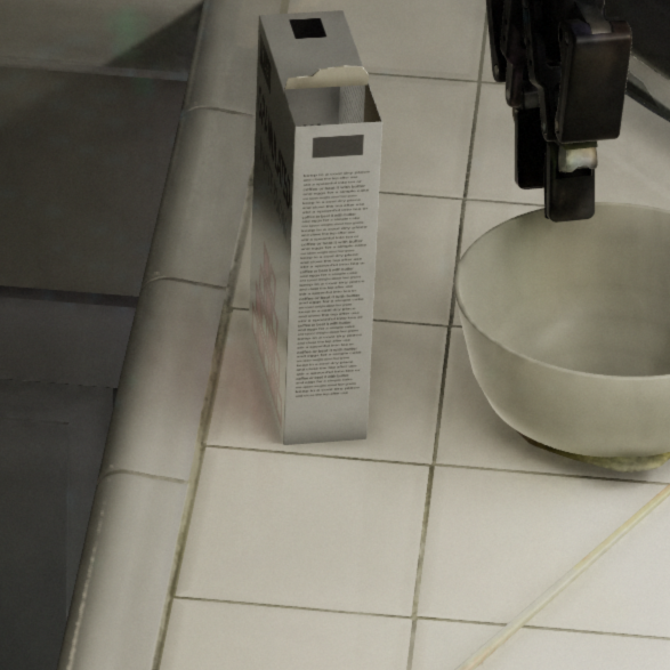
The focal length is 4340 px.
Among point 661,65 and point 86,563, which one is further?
point 661,65

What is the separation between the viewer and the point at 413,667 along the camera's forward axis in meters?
1.81

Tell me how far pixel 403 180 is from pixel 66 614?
501 millimetres

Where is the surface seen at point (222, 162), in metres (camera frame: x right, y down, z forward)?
(-0.055, -0.084, 2.131)

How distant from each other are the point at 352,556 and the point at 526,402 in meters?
0.11

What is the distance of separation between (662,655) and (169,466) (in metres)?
0.24

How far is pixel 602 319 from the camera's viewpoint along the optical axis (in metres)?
2.00

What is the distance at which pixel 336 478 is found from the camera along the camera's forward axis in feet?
6.29

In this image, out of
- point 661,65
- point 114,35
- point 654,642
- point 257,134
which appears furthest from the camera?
point 114,35

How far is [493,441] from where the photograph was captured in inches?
76.61

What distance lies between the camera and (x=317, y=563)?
6.121ft

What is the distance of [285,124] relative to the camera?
6.123 ft

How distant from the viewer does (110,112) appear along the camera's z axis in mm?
2330

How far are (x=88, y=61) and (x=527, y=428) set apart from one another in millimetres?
477

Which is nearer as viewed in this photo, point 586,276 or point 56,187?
point 586,276

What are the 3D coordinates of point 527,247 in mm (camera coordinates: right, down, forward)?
(88, -40, 1984)

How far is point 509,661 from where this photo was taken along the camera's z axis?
1815 mm

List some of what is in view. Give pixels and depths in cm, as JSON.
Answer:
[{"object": "thin stick", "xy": [487, 651], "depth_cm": 181.4}]
